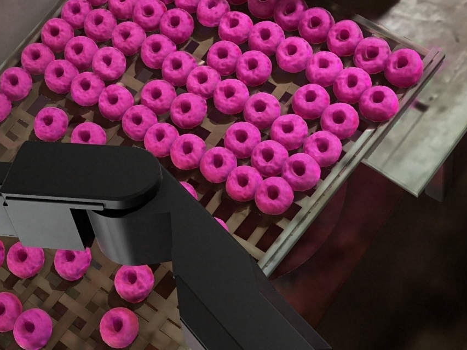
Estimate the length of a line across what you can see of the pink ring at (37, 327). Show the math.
True size ≈ 5.4 cm
Edges: (13, 329), (51, 329)
Apparent size = 51 - 13 = 38 px
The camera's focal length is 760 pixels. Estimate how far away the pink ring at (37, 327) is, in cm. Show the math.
Depth = focal length * true size / apparent size = 760 * 5.4 / 38 = 108.0 cm
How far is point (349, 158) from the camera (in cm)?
111.5
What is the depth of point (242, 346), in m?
0.68
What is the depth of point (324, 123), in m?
1.13
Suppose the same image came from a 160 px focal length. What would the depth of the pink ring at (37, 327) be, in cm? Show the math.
Depth = focal length * true size / apparent size = 160 * 5.4 / 38 = 22.7 cm
